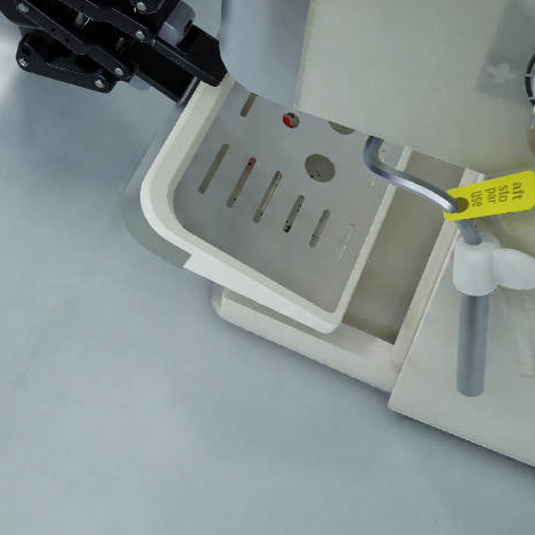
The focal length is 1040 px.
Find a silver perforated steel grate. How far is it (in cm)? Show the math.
Pixel: (199, 210)
Endpoints: (202, 142), (368, 234)
Size in the image = sqrt((368 - 202)^2 + (234 - 142)^2) = 190 px
Physical size ≈ 9.0 cm
Distance from the camera = focal length * physical size / size in the image = 1040 * 9.0 / 190 = 49.3 cm
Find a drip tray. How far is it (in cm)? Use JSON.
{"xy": [155, 227], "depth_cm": 46.9}
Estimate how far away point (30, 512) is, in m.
0.470
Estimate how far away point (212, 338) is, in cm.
51.8
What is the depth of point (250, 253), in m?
0.473
